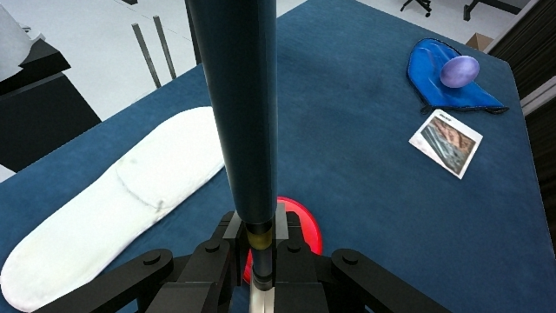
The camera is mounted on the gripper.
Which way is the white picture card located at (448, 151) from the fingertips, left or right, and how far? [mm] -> 292 mm right or so.
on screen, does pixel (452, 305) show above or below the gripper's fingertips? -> Pixel (452, 305) appears below the gripper's fingertips in the image.
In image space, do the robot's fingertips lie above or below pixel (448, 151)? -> In the photo, the robot's fingertips are below pixel (448, 151).
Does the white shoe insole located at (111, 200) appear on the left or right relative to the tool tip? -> From what I can see, left.
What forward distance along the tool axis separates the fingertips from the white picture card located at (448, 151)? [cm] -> Estimated 23.6 cm.
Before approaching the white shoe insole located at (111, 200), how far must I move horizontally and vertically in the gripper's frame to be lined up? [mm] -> The gripper should go 165 mm left and 30 mm down.
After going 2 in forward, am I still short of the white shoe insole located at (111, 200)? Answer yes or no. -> yes
